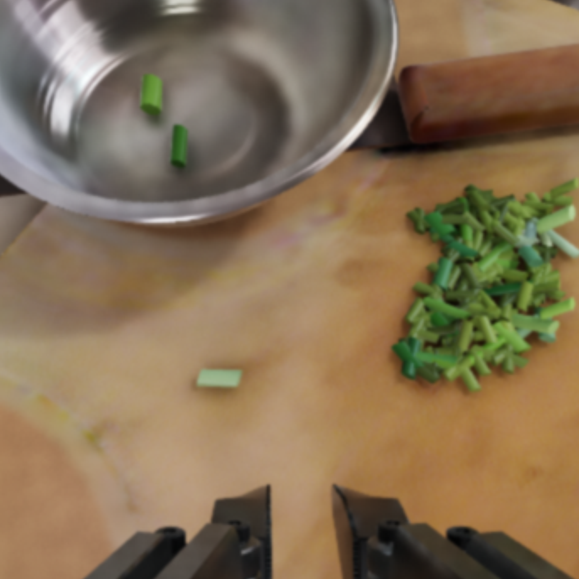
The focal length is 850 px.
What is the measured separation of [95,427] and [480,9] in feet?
0.827

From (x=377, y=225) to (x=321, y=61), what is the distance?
0.245 feet

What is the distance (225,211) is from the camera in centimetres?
27.4

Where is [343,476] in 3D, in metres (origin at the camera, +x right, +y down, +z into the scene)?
(0.018, 0.064, 0.289)

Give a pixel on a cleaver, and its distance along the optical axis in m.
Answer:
[416,95], 0.344 m

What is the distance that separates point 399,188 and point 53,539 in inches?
7.38

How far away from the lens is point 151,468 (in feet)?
0.950

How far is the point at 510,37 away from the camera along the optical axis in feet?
1.257

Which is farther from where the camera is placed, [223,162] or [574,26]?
[574,26]

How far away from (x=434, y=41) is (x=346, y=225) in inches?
4.11

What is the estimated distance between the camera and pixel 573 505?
28.5cm

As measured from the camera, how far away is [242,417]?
0.299 meters

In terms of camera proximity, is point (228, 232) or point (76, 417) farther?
point (228, 232)

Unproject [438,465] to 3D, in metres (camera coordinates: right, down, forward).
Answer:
(0.050, 0.060, 0.291)

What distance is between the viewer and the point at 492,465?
0.291m

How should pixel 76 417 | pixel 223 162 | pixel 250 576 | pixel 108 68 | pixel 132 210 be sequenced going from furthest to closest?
pixel 108 68 > pixel 223 162 > pixel 76 417 > pixel 132 210 > pixel 250 576

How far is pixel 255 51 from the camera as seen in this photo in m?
0.374

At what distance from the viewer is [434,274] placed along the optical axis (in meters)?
0.324
